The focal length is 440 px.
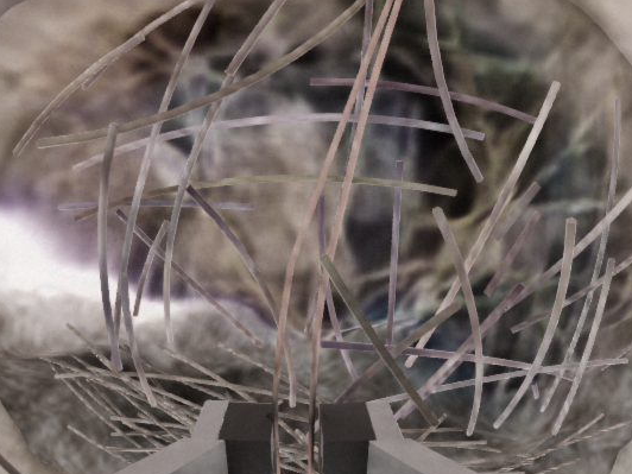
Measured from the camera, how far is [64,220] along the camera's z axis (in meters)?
0.123

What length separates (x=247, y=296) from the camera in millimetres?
136

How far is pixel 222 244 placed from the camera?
133 mm

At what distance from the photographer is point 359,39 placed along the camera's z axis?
0.103m

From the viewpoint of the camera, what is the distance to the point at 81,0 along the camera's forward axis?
0.267 ft

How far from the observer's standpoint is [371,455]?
0.232 feet

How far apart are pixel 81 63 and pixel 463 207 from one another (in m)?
0.111

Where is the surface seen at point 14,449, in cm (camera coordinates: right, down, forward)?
(-12.7, 8.8, 14.0)

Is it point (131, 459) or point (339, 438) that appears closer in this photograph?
point (339, 438)

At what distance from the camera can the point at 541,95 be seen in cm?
10.2

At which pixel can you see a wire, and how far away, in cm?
(322, 117), 9.1 cm

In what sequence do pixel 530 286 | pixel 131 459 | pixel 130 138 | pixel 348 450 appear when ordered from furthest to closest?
pixel 131 459
pixel 130 138
pixel 530 286
pixel 348 450

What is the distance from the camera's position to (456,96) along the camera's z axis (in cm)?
9.5

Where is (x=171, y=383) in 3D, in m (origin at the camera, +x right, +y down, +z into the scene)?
(-0.051, 0.051, 0.143)

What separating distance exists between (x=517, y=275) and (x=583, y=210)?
2.9cm

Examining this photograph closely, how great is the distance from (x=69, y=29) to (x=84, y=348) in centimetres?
9.6

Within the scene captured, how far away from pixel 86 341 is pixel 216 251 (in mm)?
50

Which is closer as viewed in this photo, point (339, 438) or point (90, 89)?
point (339, 438)
